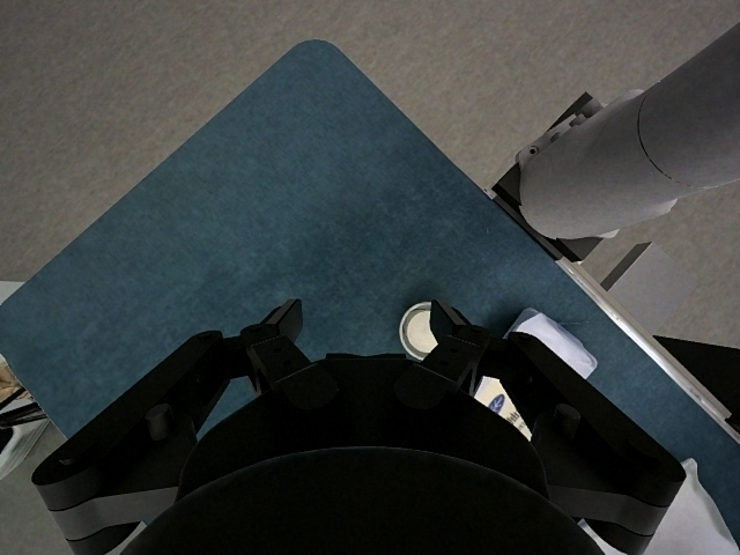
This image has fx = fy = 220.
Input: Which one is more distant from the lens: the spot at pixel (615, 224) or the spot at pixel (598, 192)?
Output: That's the spot at pixel (615, 224).
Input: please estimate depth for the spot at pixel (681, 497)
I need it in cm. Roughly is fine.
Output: I'd say 30 cm.
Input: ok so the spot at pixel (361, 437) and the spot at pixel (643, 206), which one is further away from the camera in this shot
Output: That would be the spot at pixel (643, 206).
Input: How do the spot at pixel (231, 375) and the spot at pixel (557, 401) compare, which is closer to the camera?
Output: The spot at pixel (557, 401), by the look of it.
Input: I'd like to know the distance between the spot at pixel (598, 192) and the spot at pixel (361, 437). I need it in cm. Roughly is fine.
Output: Best guess: 35 cm.
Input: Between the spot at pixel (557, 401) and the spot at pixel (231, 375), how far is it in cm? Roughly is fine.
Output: That's roughly 12 cm.
